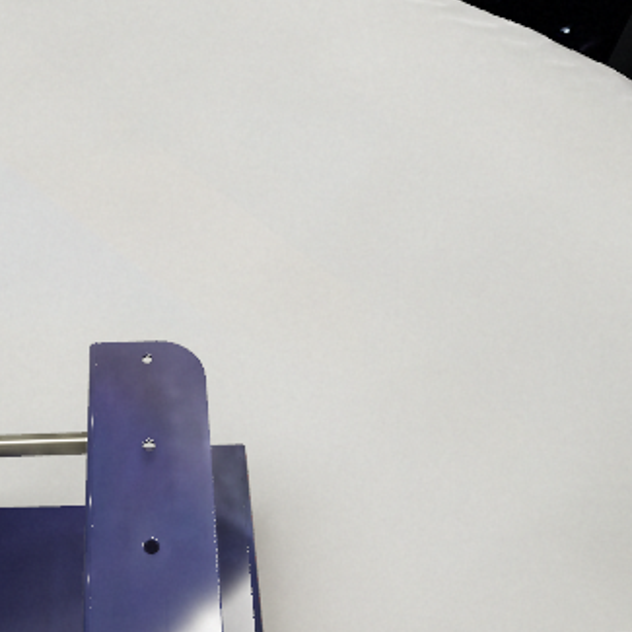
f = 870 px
Distance from camera to the surface at [514, 67]: does it exceed 800mm?
Answer:
no
Depth reading at the surface at [325, 529] in millimetres? Tell me briefly.
Answer:
Close to 254mm.
I'd like the distance from the camera to the surface at [10, 461]. [millimetres] Tell me briefly.
Answer:
Looks like 250mm.
How far would I have to move to get from the surface at [457, 236] to the surface at [510, 524] in a straight line in millimetres? Tell me briefly.
Answer:
~108mm
For this image, determine the depth of the surface at [271, 483]. [millimetres] Tell me briefly.
Answer:
I'd say 261mm.
Find the depth of the surface at [510, 524]. [millimetres] Tell me briefly.
Answer:
About 266mm from the camera.
Work out how far the surface at [417, 214] is from the camera's viewpoint. [millimetres] Tell me briefly.
Answer:
Depth: 334mm.
